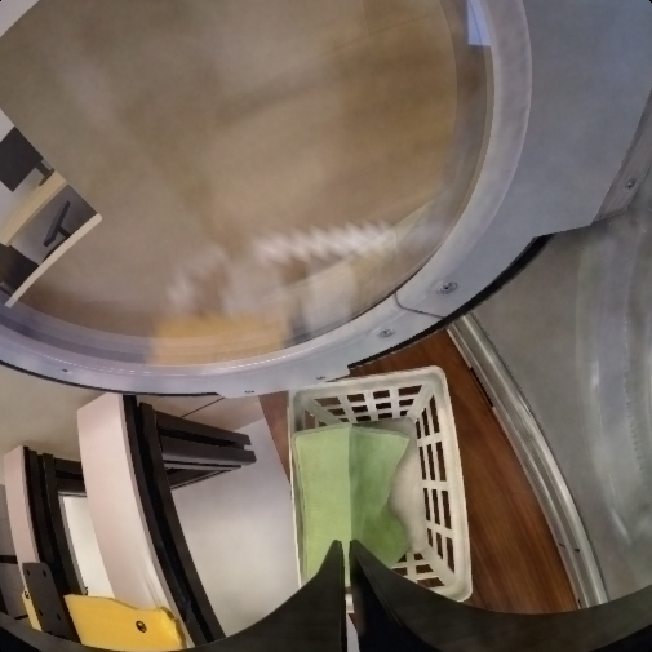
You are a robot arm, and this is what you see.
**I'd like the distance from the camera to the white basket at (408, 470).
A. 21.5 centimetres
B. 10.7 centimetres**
A

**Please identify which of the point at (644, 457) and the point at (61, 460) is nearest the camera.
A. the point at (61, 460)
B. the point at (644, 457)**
B

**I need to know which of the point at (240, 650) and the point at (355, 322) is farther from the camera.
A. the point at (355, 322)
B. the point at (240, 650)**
A

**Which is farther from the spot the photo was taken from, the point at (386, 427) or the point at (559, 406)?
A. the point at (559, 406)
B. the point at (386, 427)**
B

